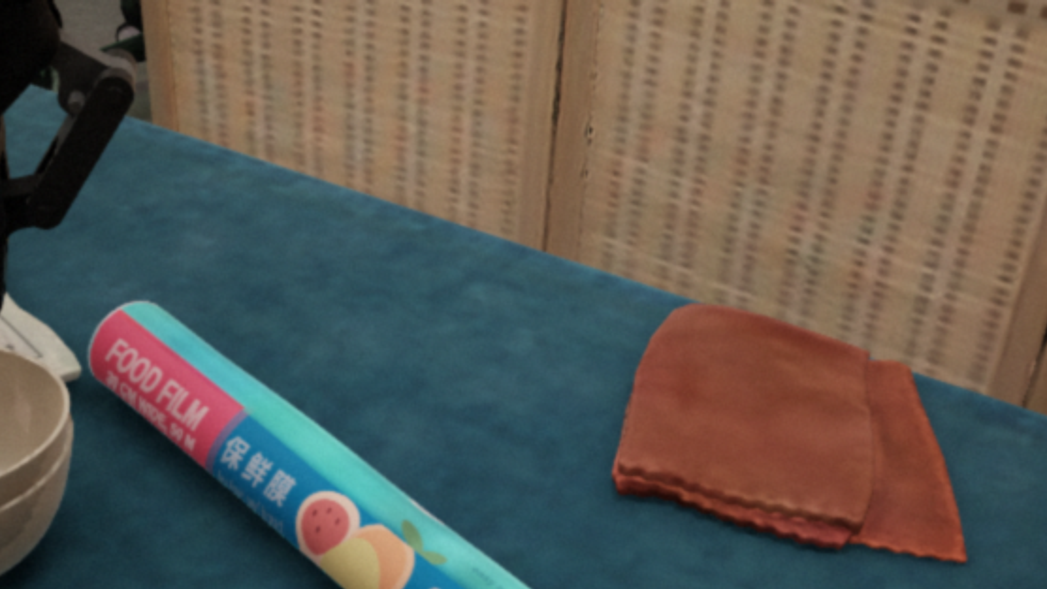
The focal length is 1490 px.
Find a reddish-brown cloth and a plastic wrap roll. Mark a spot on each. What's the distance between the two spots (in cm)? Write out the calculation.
Reddish-brown cloth: pixel (797, 458), depth ≈ 71.0 cm
Plastic wrap roll: pixel (370, 546), depth ≈ 60.2 cm
Gap across the image ≈ 19.7 cm
Depth gap = 71.0 - 60.2 = 10.8 cm
Distance = sqrt(gap across the image^2 + depth gap^2) = sqrt(19.7^2 + 10.8^2) = 22.5 cm
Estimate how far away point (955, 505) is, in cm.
70.8
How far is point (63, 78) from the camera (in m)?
0.464
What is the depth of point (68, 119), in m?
0.479
